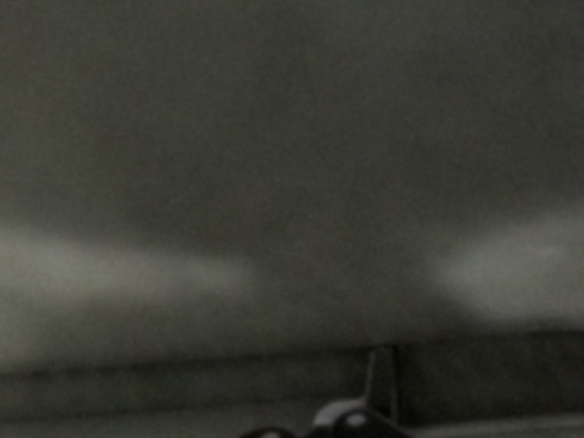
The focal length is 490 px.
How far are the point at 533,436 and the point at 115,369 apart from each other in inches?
5.95

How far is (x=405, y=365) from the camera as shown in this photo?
15.7 cm

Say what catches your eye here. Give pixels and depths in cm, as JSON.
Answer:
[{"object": "drip tray", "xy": [540, 382], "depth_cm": 13.8}]

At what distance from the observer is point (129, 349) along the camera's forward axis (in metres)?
0.181

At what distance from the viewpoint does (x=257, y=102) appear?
9.1cm

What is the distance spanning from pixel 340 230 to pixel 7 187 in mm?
67

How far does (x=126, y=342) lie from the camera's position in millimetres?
176

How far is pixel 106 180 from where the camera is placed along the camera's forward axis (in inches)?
4.41

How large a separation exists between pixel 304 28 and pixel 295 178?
0.033 metres

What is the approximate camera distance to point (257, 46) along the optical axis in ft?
0.272

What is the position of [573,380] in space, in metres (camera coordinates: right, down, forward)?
(0.091, 0.052, 0.136)

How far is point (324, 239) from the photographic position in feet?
0.395

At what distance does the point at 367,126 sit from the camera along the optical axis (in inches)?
3.62

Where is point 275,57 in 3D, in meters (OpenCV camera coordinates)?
(-0.001, -0.024, 0.084)
